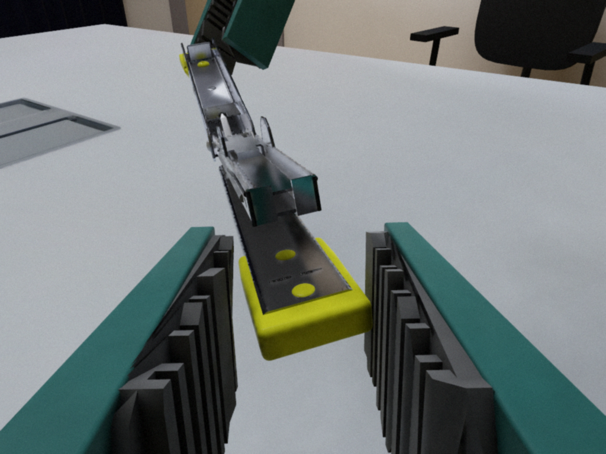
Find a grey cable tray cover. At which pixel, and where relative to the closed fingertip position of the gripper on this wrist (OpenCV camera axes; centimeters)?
[46, 117], offset (-43.7, -19.9, 69.7)

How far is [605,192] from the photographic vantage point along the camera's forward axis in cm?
53.0

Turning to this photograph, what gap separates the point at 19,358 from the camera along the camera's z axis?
0.32m

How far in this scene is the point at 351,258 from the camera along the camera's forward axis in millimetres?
421

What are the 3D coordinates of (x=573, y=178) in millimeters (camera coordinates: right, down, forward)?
(334, -59, 562)

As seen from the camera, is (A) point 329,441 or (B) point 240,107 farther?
(A) point 329,441

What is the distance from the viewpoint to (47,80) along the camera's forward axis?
3.290ft

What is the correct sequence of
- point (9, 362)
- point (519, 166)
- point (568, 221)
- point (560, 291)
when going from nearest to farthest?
point (9, 362) < point (560, 291) < point (568, 221) < point (519, 166)

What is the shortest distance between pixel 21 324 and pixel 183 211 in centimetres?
19.5

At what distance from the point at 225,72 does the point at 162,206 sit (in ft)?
1.19

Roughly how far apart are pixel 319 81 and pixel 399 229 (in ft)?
3.15

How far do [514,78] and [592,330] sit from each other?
0.79 metres

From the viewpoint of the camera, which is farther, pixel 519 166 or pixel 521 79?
pixel 521 79

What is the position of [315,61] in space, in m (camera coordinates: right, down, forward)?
(0.031, -0.420, 1.154)

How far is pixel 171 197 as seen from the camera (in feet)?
1.73

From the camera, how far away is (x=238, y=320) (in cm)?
35.2

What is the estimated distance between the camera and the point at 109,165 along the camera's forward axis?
0.61 m

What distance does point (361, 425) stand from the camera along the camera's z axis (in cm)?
27.4
